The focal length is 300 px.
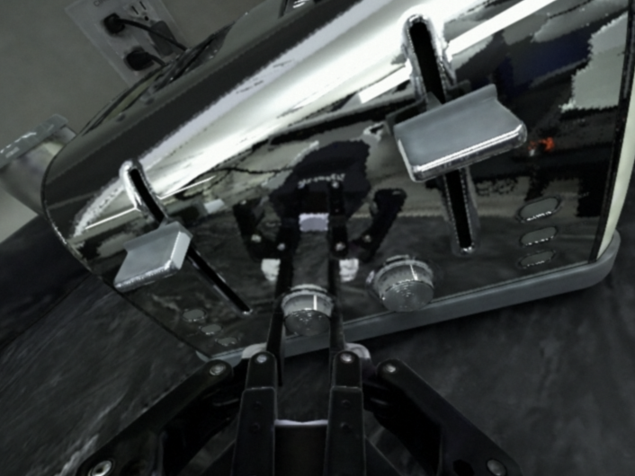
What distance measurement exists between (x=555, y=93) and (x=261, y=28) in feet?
0.39

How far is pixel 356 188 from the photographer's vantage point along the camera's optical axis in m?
0.12

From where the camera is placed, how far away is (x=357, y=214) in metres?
0.13

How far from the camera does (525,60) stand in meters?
0.10

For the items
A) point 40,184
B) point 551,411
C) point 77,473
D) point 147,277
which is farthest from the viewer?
point 40,184

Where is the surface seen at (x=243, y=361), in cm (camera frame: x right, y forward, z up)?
(-3.5, 14.1, -5.8)

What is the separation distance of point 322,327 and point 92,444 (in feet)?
0.79

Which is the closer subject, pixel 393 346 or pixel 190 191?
pixel 190 191

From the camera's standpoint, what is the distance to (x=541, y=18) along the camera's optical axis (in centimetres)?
9.2

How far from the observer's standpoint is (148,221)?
0.14m

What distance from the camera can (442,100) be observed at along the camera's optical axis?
0.385ft

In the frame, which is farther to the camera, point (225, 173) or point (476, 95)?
point (225, 173)

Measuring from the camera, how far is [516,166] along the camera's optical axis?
4.64 inches

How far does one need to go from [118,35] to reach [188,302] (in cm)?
43.1

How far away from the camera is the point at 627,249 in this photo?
0.583 feet

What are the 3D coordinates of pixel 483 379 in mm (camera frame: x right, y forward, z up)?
(91, 165, -78)

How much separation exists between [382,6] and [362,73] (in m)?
0.02
